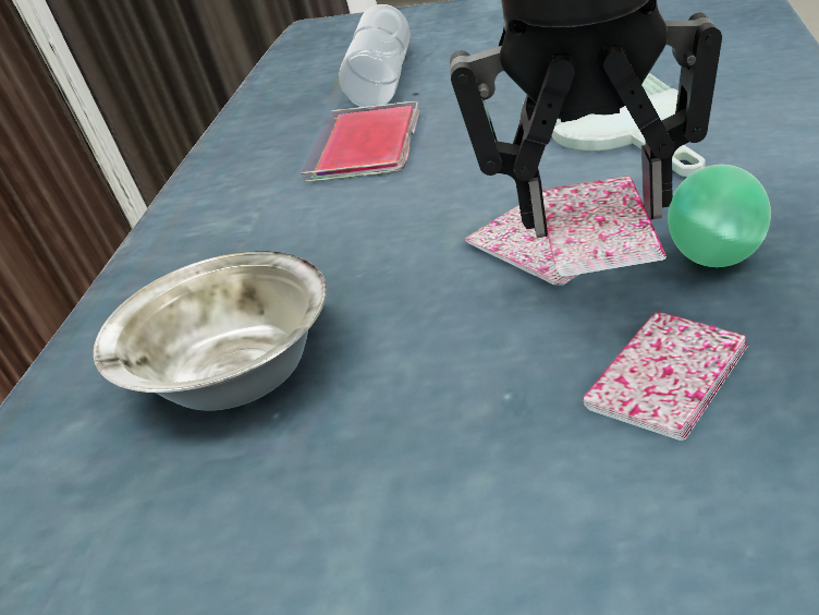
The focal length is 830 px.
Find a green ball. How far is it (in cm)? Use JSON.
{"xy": [704, 226], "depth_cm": 49.9}
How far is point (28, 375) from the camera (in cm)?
54.6
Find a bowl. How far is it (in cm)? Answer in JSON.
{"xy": [153, 339], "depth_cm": 51.6}
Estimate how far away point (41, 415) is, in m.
0.51
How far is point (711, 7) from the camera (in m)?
0.91
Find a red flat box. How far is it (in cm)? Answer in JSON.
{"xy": [375, 148], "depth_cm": 72.0}
